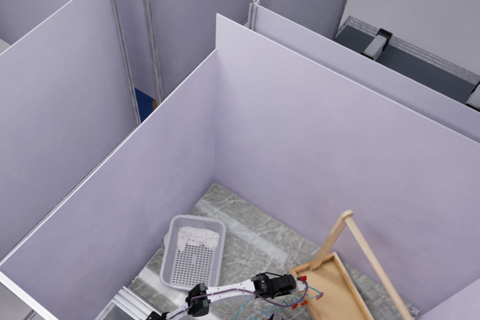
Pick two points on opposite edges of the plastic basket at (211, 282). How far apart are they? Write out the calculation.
Actual span ~ 26.7 cm
Edge pixels: (164, 249), (222, 257)
Apparent span = sqrt((222 - 164)**2 + (257 - 249)**2) = 59 px
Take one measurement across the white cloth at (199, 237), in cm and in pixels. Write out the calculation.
Actual span ~ 20.4 cm
Edge pixels: (177, 239), (218, 236)
Apparent span = sqrt((218 - 177)**2 + (239 - 236)**2) = 41 px
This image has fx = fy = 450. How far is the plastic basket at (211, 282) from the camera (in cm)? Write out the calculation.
Depth = focal length * actual span / apparent span = 450 * 26.7 / 59 = 203.6 cm
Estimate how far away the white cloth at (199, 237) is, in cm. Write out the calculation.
Depth = focal length * actual span / apparent span = 450 * 20.4 / 41 = 223.9 cm
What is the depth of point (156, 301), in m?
2.085
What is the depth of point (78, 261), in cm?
162.1
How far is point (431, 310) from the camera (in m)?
2.013
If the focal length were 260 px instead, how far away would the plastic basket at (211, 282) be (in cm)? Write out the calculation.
Depth = focal length * actual span / apparent span = 260 * 26.7 / 59 = 117.7 cm
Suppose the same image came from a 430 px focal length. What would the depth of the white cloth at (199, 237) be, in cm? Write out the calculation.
Depth = focal length * actual span / apparent span = 430 * 20.4 / 41 = 214.0 cm
